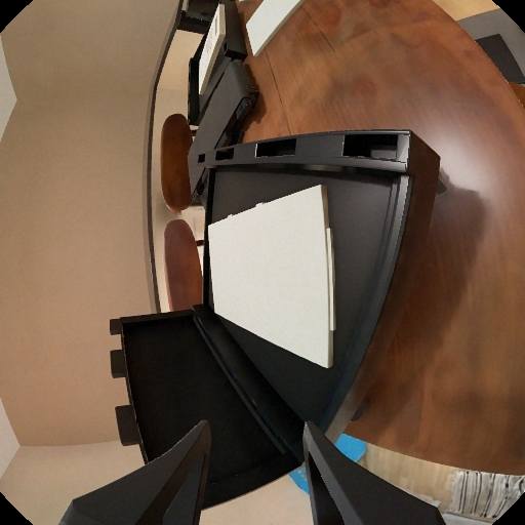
Question: How far left/right must the TCP travel to sit in line with the black base tray at (362, 203) in cm? Leave out the unit. Positive means right.
Answer: +8

Question: Are the gripper fingertips closer than 9 centimeters to point (474, 278)?
Answer: no

Question: Required end-effector translation to point (413, 120) in cm? Leave out the unit. Use signs: + is right and down and forward.
Answer: (+16, -21, +12)

